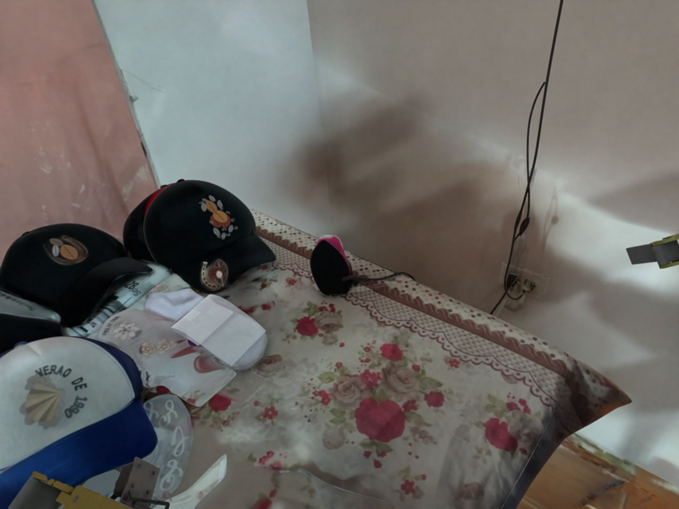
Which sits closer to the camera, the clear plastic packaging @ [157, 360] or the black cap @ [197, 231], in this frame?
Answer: The nearer one is the clear plastic packaging.
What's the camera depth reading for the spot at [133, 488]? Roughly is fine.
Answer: Roughly 35 cm from the viewpoint.
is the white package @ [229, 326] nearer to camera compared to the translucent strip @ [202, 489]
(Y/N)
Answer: N.
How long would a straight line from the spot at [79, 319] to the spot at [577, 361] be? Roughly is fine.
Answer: Roughly 74 cm in a straight line.
